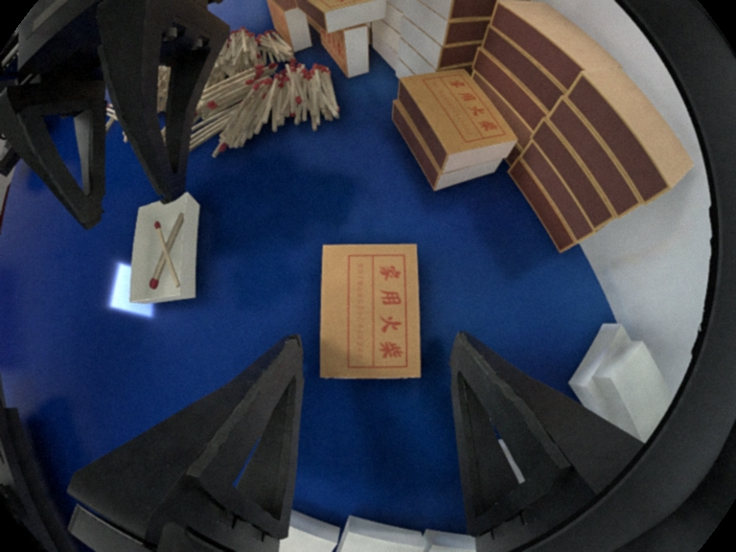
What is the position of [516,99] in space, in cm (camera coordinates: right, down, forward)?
(6.7, -8.0, 10.6)

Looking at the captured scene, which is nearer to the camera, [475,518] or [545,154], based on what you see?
[475,518]

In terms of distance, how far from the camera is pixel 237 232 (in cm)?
13.1

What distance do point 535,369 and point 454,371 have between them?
0.05 meters

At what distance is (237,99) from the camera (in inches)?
5.84

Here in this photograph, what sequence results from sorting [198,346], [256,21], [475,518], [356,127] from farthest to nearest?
[256,21] → [356,127] → [198,346] → [475,518]

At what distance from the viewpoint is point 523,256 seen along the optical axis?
12.6 centimetres

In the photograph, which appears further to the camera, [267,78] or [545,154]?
[267,78]

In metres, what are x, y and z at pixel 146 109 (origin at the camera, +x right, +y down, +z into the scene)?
(-0.070, -0.053, 0.065)

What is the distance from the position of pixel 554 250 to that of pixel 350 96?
0.456ft

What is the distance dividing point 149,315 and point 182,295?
0.111 ft

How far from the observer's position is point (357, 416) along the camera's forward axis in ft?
0.37

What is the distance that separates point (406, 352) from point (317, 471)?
6.7 cm

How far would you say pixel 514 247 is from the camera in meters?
0.13

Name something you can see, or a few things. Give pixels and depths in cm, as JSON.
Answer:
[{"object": "white tray", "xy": [609, 339], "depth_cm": 10.4}, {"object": "tan matchbox", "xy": [379, 291], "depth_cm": 10.8}]

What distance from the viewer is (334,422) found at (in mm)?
111

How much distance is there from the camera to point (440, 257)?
126 millimetres

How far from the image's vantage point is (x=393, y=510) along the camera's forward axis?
101 mm
